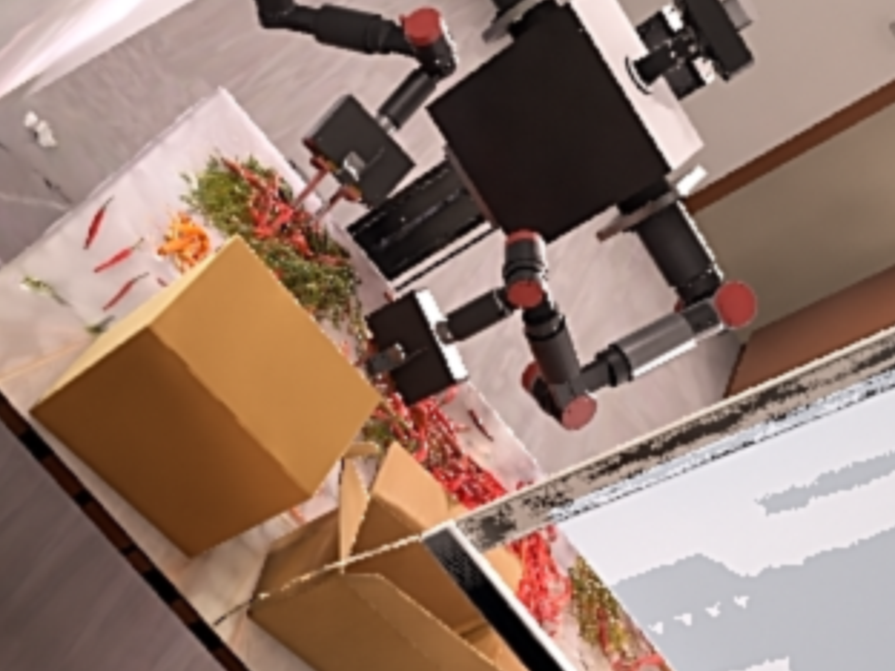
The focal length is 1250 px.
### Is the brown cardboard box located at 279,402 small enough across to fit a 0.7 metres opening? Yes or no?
yes

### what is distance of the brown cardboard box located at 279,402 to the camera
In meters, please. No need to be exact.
~1.4 metres

